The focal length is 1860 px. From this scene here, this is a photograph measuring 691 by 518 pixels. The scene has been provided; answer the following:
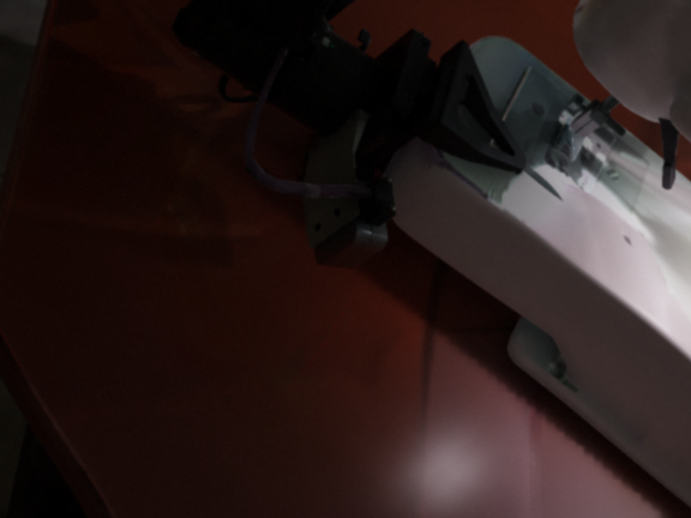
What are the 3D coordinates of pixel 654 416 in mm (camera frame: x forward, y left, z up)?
(1168, -194, -99)

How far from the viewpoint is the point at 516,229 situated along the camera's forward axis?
1.101 m

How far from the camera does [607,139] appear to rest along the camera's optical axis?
116.9 centimetres

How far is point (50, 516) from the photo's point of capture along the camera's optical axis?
1.840 metres

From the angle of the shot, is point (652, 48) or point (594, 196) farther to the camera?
point (594, 196)

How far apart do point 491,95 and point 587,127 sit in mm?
63

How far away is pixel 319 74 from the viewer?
1.068 meters

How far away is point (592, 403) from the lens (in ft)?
3.866

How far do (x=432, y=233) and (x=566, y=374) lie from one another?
0.439ft

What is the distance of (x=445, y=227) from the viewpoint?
111.8cm

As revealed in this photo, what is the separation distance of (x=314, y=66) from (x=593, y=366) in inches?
10.39

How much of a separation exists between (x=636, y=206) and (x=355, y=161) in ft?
0.616

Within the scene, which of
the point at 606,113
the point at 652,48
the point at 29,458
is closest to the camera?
the point at 652,48

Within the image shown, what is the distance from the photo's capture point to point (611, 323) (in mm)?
1128

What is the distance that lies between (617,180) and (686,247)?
0.061 metres

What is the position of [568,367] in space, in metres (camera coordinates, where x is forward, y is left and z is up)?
(1.171, -0.140, -0.068)

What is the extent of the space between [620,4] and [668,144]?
0.347 feet

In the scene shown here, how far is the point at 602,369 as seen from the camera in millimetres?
1159

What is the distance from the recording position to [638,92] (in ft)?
3.477

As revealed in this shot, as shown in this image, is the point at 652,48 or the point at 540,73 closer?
the point at 652,48

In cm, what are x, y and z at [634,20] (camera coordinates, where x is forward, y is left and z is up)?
(101.4, -15.7, 13.0)

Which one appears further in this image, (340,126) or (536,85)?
(536,85)

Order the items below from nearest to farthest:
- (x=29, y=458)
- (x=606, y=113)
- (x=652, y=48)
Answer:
(x=652, y=48), (x=606, y=113), (x=29, y=458)
